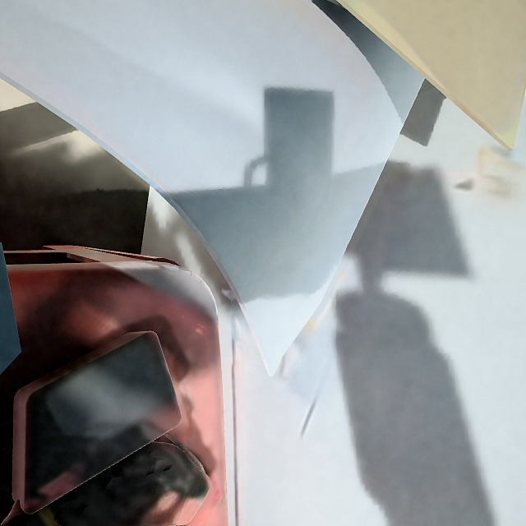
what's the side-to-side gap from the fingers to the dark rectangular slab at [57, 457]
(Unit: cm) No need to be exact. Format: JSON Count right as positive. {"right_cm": -13}
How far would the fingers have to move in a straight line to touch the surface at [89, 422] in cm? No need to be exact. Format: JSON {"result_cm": 30}
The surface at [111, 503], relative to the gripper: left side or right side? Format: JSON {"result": "left"}
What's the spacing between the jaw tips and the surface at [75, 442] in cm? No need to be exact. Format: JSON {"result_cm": 30}
